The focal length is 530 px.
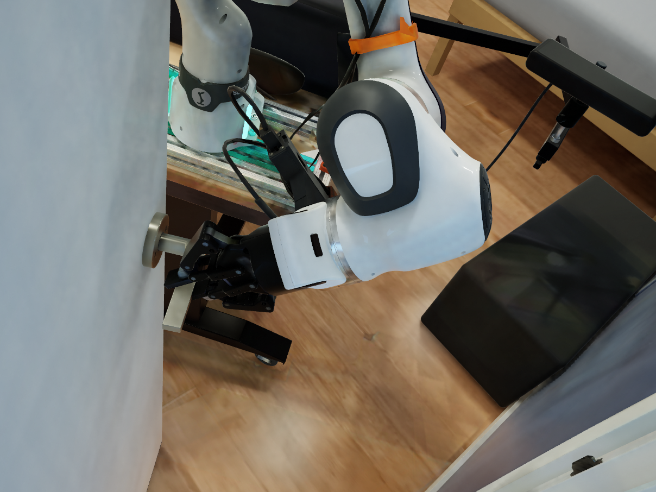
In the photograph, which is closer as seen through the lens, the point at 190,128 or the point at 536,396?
the point at 190,128

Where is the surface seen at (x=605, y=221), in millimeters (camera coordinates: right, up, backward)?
(986, 87, -1855)

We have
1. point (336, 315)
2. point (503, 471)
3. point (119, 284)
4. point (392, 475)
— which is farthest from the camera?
point (336, 315)

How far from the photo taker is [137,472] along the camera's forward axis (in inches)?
40.04

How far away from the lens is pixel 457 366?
174.0cm

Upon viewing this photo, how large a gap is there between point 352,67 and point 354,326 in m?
1.28

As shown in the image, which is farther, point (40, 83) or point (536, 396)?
point (536, 396)

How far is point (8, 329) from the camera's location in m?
0.29

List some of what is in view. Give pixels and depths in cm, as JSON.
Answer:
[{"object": "black case", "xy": [581, 284], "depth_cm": 162.6}]

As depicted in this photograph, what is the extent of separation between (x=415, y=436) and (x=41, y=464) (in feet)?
4.27

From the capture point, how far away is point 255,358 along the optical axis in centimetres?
158.0

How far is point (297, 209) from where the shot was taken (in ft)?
1.78

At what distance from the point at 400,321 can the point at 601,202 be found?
34.38 inches

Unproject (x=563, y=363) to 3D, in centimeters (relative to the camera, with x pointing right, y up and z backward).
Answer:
(64.3, -31.9, -142.5)

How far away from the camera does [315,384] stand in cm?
157.6

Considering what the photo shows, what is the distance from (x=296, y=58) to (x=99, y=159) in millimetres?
869

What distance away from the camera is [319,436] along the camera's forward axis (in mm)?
1481

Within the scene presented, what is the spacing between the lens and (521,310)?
1496 mm
